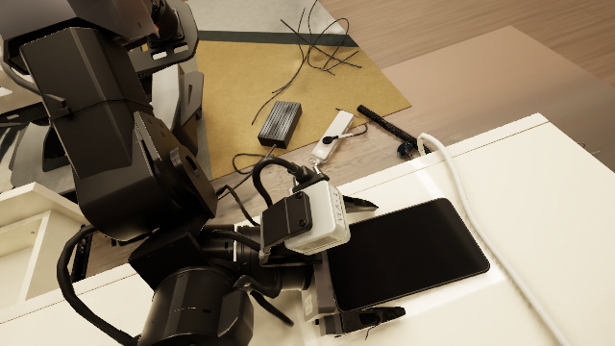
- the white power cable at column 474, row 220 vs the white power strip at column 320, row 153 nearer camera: the white power cable
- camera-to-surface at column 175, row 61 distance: 592 mm
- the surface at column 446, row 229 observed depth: 288 mm
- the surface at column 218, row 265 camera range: 195 mm
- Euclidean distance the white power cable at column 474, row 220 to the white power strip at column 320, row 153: 634 mm
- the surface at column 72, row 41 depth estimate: 168 mm
